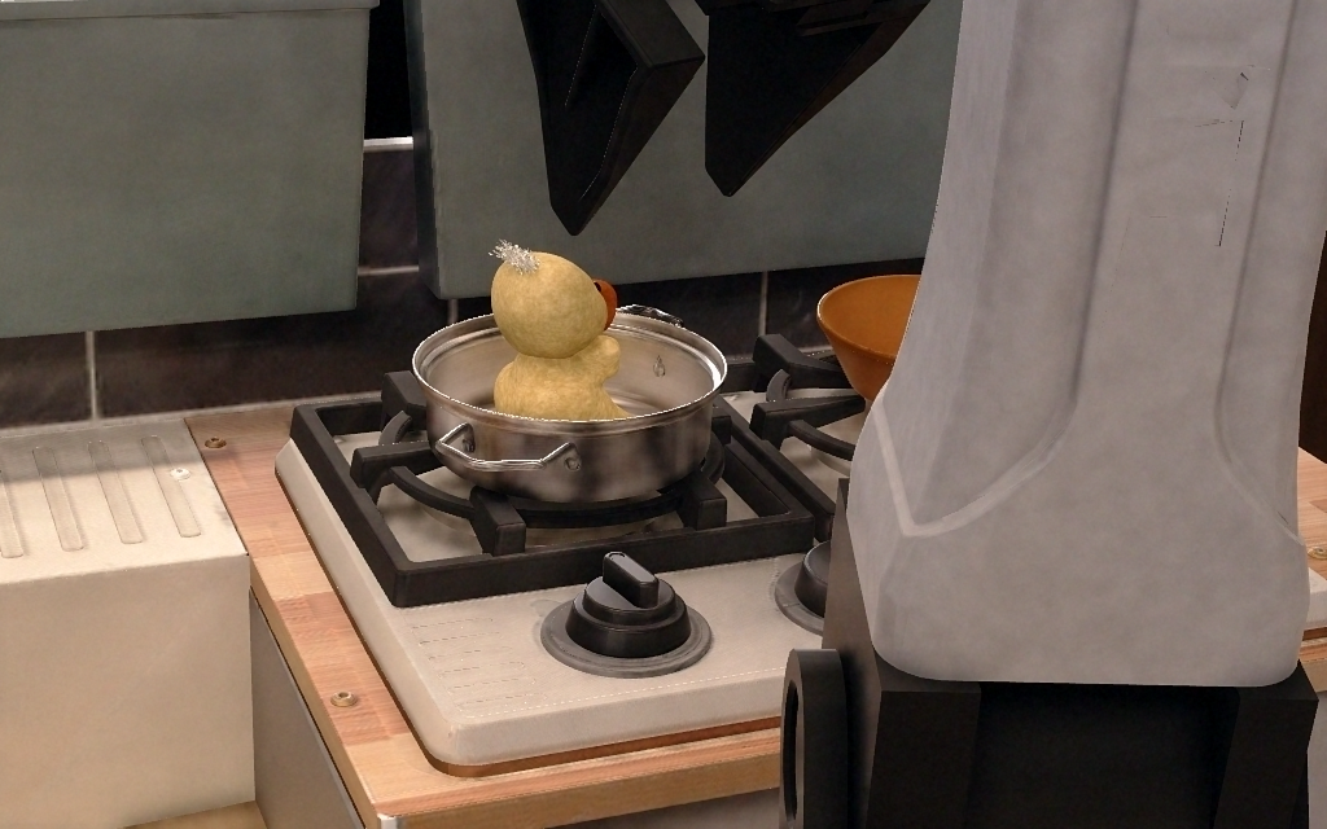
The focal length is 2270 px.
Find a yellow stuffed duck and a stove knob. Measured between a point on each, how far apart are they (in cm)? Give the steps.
Yellow stuffed duck: pixel (563, 333), depth ≈ 68.5 cm
Stove knob: pixel (635, 599), depth ≈ 63.6 cm
Offset across the image ≈ 7.9 cm
Depth offset = 68.5 − 63.6 = 4.9 cm
Distance = √(offset across the image² + depth offset²) = √(7.9² + 4.9²) = 9.3 cm
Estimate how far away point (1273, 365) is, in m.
0.317
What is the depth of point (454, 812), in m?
0.588
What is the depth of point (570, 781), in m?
0.601
